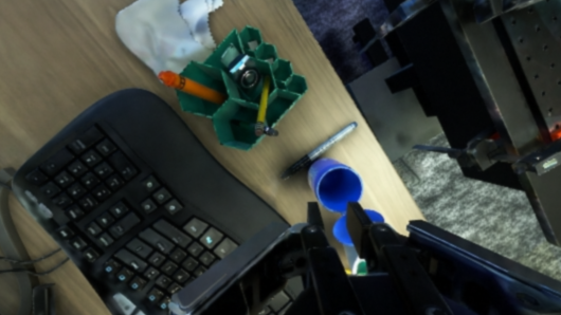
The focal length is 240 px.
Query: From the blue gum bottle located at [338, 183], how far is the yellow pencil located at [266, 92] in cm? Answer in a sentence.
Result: The real-world distance between the blue gum bottle located at [338, 183] and the yellow pencil located at [266, 92] is approximately 16.9 centimetres.
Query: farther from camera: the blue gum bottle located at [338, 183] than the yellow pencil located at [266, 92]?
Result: yes
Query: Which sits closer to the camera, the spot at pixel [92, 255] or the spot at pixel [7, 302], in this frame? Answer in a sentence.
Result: Of the two, the spot at pixel [92, 255] and the spot at pixel [7, 302], the one nearest the camera is the spot at pixel [92, 255].
